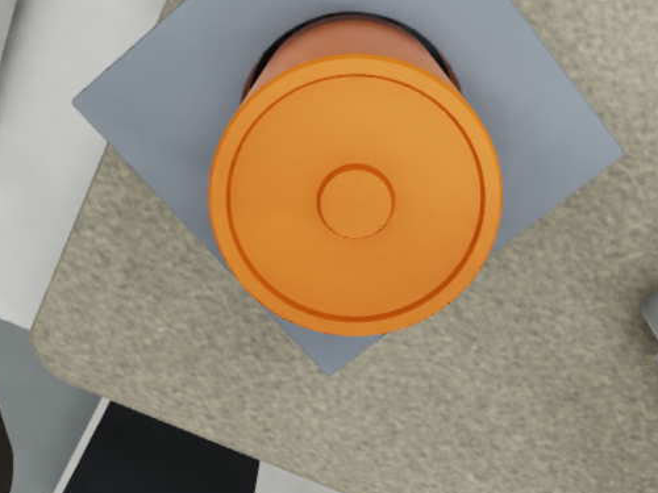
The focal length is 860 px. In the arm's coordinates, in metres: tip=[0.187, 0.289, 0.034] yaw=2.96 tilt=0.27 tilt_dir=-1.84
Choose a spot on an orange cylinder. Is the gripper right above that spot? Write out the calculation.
Orange cylinder: at (309, 232)
Where the gripper would land: (353, 267)
Offset right in the image ≈ -0.007 m
Offset up in the image ≈ 0.007 m
Image right, in the arm's axes = (cos(yaw), sin(yaw)) = (cos(2.96), sin(2.96)) = (-0.984, 0.181)
Image up, in the arm's axes = (-sin(yaw), cos(yaw)) = (-0.181, -0.984)
Move = offset right × image right + offset up × image up = -0.007 × (-0.984, 0.181) + 0.007 × (-0.181, -0.984) = (0.006, -0.008) m
New position = tip + move = (0.187, 0.289) + (0.006, -0.008) = (0.193, 0.281) m
Length of the move = √(0.006² + (-0.008)²) = 0.010 m
Lined up (within 0.02 m)? 0.010 < 0.02, so yes
